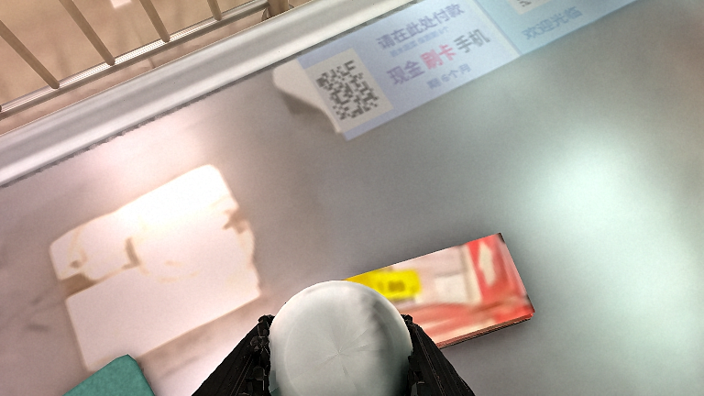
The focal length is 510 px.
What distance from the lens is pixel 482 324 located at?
278 mm

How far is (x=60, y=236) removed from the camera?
0.33 m

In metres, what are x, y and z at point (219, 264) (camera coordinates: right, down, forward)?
(-0.083, 0.041, 0.318)

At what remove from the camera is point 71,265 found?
1.051 ft

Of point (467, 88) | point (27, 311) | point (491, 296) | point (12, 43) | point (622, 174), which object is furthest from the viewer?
point (12, 43)

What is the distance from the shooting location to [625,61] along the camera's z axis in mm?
370

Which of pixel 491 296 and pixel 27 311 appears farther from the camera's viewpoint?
pixel 27 311

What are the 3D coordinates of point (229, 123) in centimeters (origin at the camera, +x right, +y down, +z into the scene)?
(-8.6, -5.2, 35.8)

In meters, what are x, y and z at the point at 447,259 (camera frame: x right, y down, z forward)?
(0.055, 0.035, 0.293)

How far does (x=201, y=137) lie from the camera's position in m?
0.35

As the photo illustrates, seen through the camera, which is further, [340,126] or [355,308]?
[340,126]

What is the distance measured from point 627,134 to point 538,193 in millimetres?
79

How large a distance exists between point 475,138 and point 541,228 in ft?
0.24

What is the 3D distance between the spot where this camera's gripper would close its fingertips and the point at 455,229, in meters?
0.24

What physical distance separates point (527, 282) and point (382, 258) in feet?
0.29

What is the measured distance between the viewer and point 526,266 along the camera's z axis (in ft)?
1.03

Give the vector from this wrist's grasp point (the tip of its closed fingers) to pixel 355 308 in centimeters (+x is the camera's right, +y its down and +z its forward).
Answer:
(0.3, -1.0, -1.7)

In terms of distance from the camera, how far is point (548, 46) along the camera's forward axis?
1.237 ft

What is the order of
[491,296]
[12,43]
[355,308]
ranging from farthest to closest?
[12,43], [491,296], [355,308]

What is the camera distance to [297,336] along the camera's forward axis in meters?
0.08

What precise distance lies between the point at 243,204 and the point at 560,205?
20.5 centimetres

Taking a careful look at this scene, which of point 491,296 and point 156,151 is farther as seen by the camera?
point 156,151

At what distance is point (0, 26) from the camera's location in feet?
3.42

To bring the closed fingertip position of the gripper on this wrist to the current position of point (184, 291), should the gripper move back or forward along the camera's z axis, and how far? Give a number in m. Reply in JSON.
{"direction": "forward", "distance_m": 0.216}

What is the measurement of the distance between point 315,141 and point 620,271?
210 mm

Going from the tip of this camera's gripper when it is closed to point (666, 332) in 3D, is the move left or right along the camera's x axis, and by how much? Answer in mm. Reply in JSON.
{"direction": "right", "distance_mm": 185}
